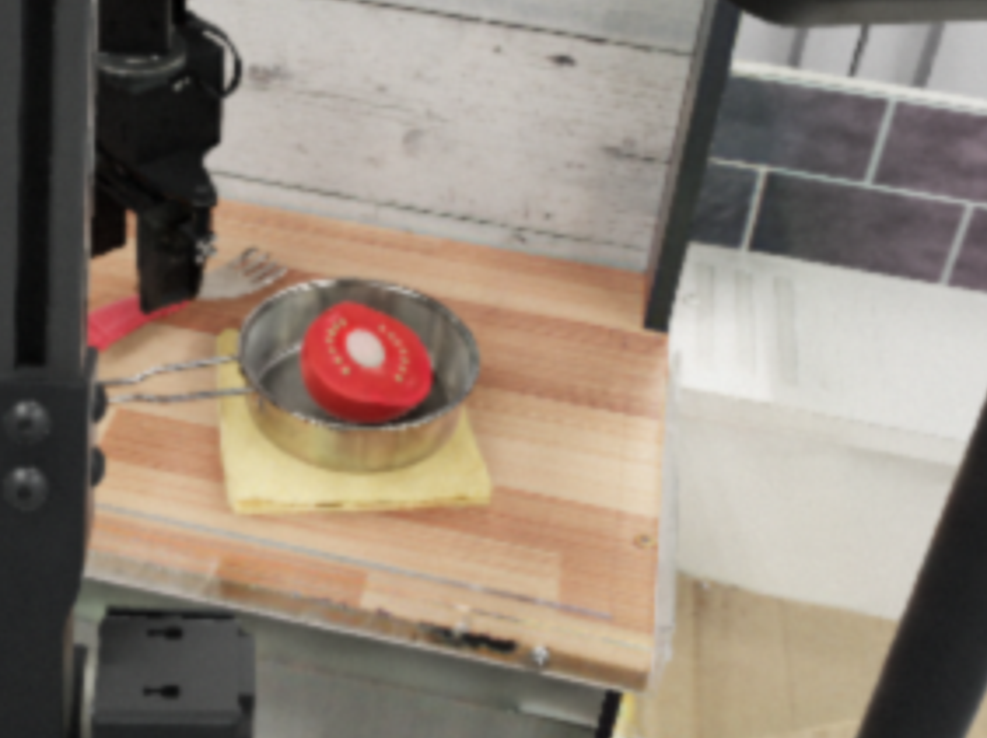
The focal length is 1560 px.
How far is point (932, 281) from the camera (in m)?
0.77
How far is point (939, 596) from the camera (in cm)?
21.4
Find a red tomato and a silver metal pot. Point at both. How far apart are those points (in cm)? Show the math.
Red tomato: at (341, 351), depth ≈ 63.4 cm
Silver metal pot: at (411, 438), depth ≈ 61.1 cm
Difference across the image ≈ 4.2 cm
Depth difference = 63.4 - 61.1 = 2.3 cm
Straight-line distance = √(difference across the image² + depth difference²) = √(4.2² + 2.3²) = 4.8 cm
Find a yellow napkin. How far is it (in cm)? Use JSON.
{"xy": [460, 459], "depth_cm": 63.1}
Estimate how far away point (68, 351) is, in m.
0.32
